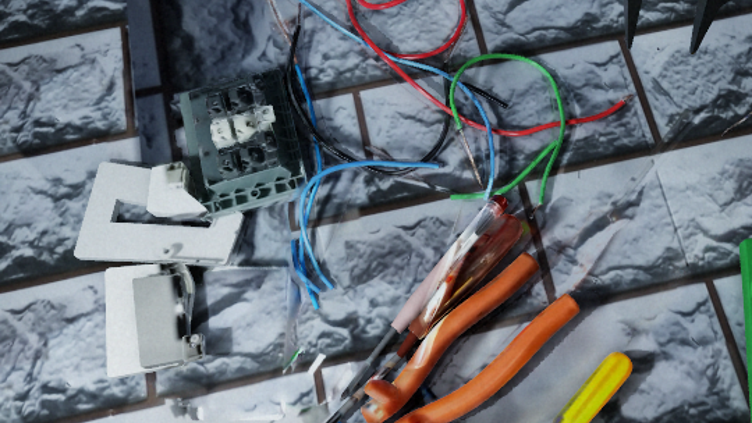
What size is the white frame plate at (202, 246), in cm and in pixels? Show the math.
True size ≈ 10.5 cm
Edge pixels: (86, 208), (244, 216)
Apparent size = sqrt((244 - 86)^2 + (216 - 208)^2) = 158 px
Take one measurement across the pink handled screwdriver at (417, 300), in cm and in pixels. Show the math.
True size ≈ 15.9 cm
Edge pixels: (341, 394), (503, 197)
Apparent size = sqrt((503 - 341)^2 + (394 - 197)^2) = 255 px
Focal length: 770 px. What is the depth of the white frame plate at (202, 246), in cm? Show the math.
Depth = focal length * true size / apparent size = 770 * 10.5 / 158 = 51.2 cm
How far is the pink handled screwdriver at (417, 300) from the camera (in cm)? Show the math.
Depth = focal length * true size / apparent size = 770 * 15.9 / 255 = 48.0 cm
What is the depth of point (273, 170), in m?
0.506
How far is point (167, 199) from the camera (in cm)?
48.8
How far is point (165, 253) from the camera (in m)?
0.492
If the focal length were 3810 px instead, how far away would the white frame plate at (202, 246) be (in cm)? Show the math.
Depth = focal length * true size / apparent size = 3810 * 10.5 / 158 = 253.2 cm
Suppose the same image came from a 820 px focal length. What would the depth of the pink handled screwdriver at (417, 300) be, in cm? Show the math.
Depth = focal length * true size / apparent size = 820 * 15.9 / 255 = 51.1 cm
